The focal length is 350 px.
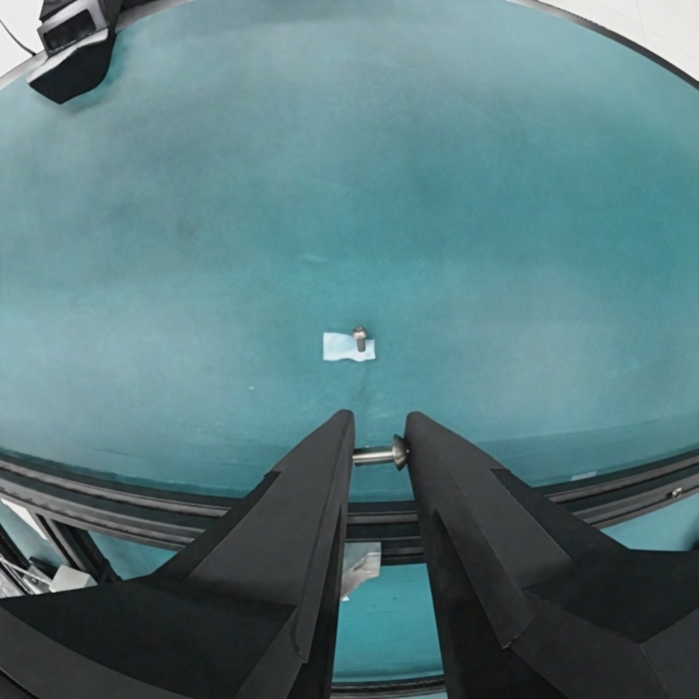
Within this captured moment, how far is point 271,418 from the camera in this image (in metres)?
0.136

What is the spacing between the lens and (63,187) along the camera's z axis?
97 mm

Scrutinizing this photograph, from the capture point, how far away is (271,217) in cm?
10.7

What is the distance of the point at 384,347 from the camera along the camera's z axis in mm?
125

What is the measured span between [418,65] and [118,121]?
0.349 ft

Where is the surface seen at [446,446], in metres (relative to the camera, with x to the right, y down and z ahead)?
(0.019, 0.019, 0.066)

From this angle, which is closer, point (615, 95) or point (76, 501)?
point (615, 95)

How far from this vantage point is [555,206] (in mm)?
105

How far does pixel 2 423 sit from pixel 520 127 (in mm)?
307

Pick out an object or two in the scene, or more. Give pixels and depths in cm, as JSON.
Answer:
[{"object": "screw", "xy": [388, 450], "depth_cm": 7.9}]

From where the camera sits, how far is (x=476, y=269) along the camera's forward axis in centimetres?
11.4

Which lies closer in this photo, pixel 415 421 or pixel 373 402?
pixel 415 421

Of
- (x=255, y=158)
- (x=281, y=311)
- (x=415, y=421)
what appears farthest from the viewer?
(x=281, y=311)

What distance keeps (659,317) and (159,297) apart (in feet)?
0.706

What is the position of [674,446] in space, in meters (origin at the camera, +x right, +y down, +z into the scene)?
(0.210, 0.062, 0.154)

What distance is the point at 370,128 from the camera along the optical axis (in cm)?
9.6

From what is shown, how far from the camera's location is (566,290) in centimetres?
11.7

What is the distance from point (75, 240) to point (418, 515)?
152mm
